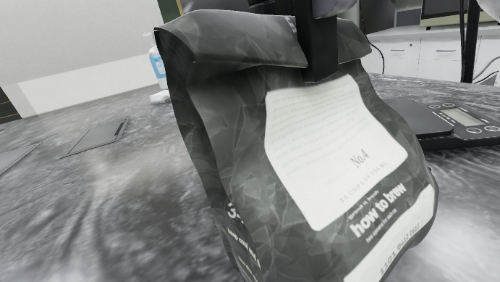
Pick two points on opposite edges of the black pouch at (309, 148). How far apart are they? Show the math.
Physical size ≈ 12.9 cm
Edges: (204, 189), (399, 114)
Size in pixels = √((399 - 204)² + (189 - 114)²) = 209 px
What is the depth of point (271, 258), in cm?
9.6
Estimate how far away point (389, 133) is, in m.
0.14
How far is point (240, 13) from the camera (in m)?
0.09
